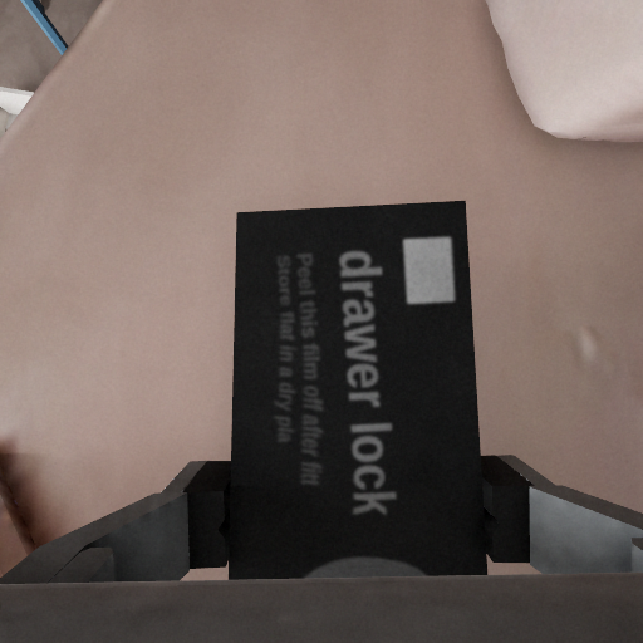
Out of pixel (422, 559) and pixel (333, 1), closest to the camera is pixel (422, 559).
Out of pixel (462, 631) and pixel (474, 21), closest to the camera is pixel (462, 631).
Out of pixel (587, 433) and pixel (411, 495), closest to the camera is pixel (411, 495).
